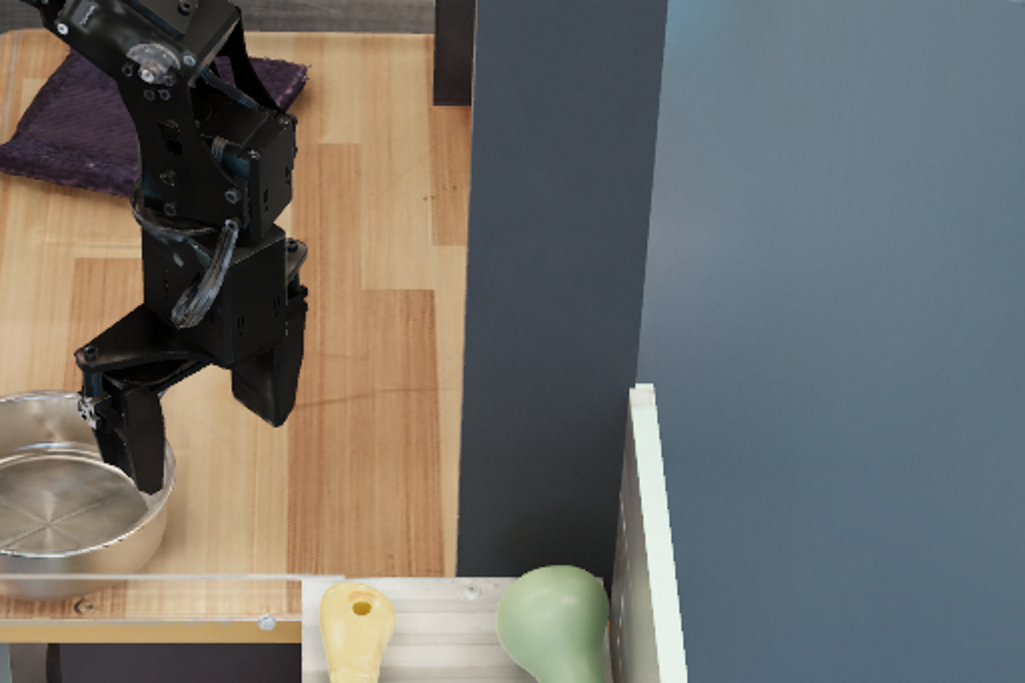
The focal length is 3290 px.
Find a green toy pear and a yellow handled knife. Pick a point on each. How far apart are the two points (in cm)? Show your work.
Green toy pear: at (546, 600), depth ≈ 114.4 cm
Yellow handled knife: at (356, 618), depth ≈ 116.9 cm
Offset in the image plane ≈ 6.7 cm
Depth offset = 116.9 − 114.4 = 2.5 cm
Total distance = √(offset in the image plane² + depth offset²) = √(6.7² + 2.5²) = 7.2 cm
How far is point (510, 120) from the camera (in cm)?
106.9
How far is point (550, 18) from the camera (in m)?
1.043
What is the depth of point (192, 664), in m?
1.235
